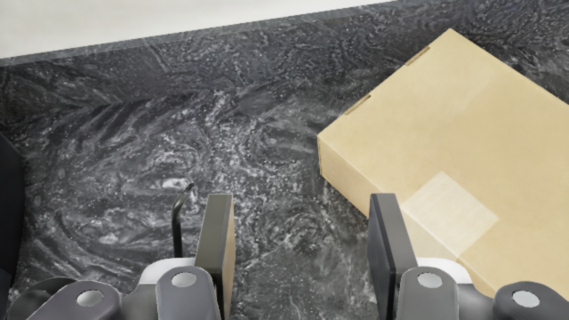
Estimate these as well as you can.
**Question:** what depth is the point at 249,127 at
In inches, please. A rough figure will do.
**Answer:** 31

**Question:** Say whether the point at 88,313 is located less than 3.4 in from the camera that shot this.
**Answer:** no

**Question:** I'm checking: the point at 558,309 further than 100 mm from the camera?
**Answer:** yes

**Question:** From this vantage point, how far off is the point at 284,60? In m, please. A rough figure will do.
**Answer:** 0.79

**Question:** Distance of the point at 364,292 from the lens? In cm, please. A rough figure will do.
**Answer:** 65

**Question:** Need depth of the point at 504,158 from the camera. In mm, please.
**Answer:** 621

